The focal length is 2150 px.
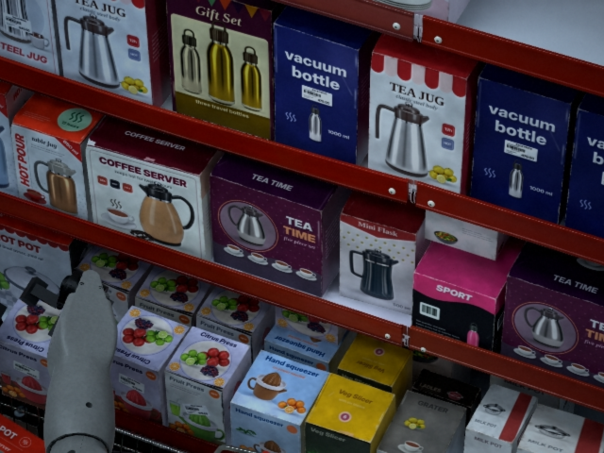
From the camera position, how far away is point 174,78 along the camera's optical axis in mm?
3289

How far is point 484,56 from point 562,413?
2.521 feet

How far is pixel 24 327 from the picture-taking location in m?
3.584

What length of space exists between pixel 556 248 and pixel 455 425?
52.0 cm

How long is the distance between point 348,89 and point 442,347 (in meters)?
0.499

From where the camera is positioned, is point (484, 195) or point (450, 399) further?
point (450, 399)

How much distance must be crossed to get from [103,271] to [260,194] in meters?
0.473

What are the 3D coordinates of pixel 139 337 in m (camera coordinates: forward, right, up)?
(3.645, -0.276, -0.188)

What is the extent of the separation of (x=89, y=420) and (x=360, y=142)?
1.887ft

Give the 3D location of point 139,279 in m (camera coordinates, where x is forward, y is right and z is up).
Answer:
(3.740, -0.283, -0.093)

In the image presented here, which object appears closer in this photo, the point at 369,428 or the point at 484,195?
the point at 484,195

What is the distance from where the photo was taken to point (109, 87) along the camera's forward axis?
333.0 cm

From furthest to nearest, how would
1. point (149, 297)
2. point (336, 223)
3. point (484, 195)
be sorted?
point (149, 297) → point (336, 223) → point (484, 195)

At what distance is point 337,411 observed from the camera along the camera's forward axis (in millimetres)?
3528

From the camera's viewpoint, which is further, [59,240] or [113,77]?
[59,240]

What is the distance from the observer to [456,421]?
3.560m

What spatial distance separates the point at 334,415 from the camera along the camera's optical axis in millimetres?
3523

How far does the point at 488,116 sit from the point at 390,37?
0.180 meters

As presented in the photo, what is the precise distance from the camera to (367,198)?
338.5 centimetres

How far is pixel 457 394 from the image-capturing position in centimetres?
360.1

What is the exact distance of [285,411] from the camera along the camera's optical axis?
139.68 inches

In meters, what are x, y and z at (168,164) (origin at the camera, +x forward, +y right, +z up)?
(3.420, -0.212, 0.098)

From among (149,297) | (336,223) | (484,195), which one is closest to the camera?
(484,195)
